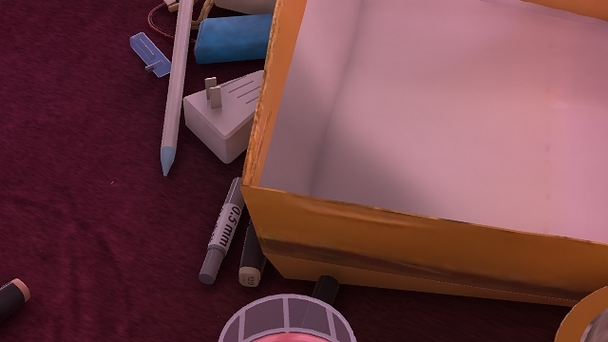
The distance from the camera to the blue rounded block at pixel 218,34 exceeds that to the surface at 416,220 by 6.4 inches.
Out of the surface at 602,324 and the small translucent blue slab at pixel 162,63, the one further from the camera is the small translucent blue slab at pixel 162,63.
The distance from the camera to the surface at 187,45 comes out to 42.9 inches.
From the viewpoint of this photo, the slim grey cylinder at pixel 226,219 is 39.0 inches away.
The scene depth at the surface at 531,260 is 36.5 inches.
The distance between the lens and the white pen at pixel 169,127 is 41.0 inches.
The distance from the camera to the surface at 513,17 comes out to 43.5 inches.
